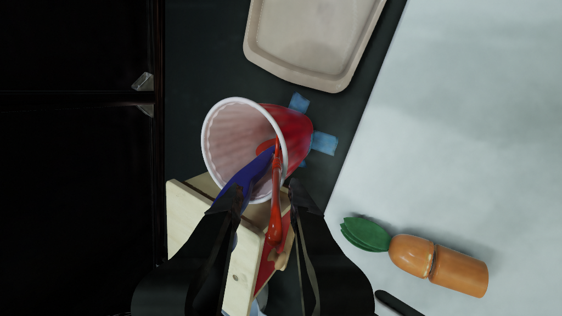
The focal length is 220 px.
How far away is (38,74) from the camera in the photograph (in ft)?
0.905

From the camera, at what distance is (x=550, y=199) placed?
0.584 ft

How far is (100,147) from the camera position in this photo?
36.9 cm

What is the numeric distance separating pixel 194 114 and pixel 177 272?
33.8 centimetres

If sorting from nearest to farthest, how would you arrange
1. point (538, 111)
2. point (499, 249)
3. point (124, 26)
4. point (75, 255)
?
point (538, 111) < point (499, 249) < point (124, 26) < point (75, 255)

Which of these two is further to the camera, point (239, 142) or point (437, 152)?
point (239, 142)

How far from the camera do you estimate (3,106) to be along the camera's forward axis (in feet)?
0.806

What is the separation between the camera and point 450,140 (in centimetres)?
20.1

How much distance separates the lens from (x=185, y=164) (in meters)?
0.426

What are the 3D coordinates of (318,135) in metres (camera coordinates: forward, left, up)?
(0.271, -0.047, 0.029)

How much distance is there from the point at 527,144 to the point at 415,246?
0.126 metres

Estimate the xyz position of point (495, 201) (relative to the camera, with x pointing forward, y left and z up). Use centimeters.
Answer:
(19.6, -19.4, -4.0)

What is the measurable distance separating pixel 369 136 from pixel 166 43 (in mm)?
360

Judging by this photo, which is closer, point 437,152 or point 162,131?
point 437,152

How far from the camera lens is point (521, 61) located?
0.166 metres

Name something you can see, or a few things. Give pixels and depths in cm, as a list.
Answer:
- orange carrot [406,258]: 21.3 cm
- red knife [276,236]: 10.7 cm
- red cup [242,137]: 26.0 cm

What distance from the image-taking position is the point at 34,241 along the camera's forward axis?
0.342m
